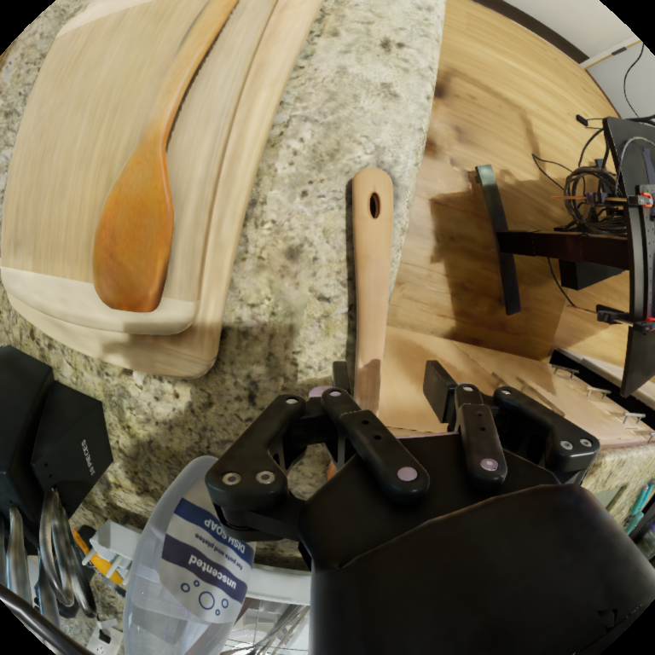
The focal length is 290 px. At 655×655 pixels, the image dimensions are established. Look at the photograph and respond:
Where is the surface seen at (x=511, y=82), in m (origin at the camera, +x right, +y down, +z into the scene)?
(0.836, -1.115, 0.809)

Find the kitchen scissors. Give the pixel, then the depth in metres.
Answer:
[55, 512], 0.138 metres

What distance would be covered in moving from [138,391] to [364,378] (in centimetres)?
22.6

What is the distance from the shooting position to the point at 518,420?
4.38 inches

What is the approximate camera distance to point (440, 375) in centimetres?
14.3

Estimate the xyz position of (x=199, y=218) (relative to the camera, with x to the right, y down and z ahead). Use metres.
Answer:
(-0.088, -0.075, 0.179)

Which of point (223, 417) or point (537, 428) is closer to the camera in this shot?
point (537, 428)

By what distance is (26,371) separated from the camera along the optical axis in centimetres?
21.3

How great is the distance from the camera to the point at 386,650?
21 mm

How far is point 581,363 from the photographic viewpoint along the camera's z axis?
0.957 metres

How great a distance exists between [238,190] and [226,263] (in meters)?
0.055

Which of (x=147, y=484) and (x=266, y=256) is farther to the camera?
(x=147, y=484)

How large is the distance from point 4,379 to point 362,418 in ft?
1.266

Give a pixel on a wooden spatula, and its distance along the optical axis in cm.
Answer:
(137,277), 18.1 cm

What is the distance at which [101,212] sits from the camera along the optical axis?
0.531 feet

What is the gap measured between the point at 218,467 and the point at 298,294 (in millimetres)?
167

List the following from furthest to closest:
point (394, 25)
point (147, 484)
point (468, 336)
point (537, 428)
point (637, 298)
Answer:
point (468, 336)
point (637, 298)
point (147, 484)
point (394, 25)
point (537, 428)

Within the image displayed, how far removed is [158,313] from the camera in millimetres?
196

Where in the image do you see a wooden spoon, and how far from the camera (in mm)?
(369, 292), 209 mm

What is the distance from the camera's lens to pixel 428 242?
3.381 ft
